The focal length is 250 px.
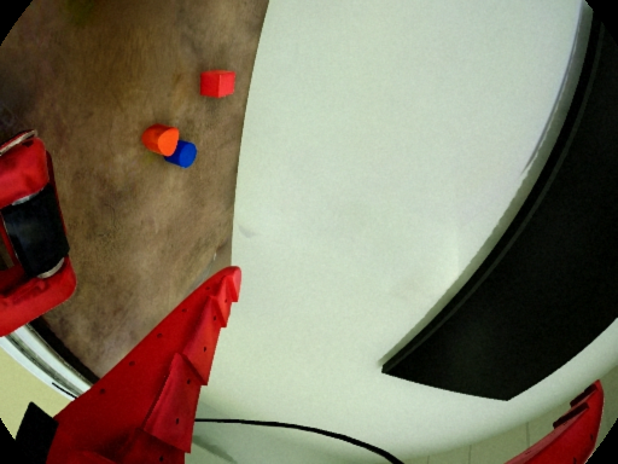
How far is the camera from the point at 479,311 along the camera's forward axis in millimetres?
512

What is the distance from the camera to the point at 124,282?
304 millimetres

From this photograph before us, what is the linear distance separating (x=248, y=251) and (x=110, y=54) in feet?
1.984

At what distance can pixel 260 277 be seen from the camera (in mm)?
745

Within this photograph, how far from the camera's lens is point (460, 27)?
26.8cm

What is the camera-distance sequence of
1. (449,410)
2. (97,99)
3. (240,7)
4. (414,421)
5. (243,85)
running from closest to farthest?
(97,99) < (240,7) < (243,85) < (449,410) < (414,421)

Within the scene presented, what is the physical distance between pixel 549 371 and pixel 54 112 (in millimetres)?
1417

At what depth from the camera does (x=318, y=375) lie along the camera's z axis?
994 millimetres

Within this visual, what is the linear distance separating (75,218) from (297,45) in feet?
1.493

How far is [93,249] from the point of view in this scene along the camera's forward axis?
22.9 cm

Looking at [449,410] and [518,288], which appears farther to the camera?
[449,410]

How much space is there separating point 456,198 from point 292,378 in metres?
1.113

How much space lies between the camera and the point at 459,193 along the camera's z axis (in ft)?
1.412

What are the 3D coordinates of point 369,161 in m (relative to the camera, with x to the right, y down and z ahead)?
(0.119, -0.138, 0.462)

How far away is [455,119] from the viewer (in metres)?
0.362

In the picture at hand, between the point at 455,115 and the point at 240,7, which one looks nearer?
the point at 240,7

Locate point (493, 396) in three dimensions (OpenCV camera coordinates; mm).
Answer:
(800, 716, 698)
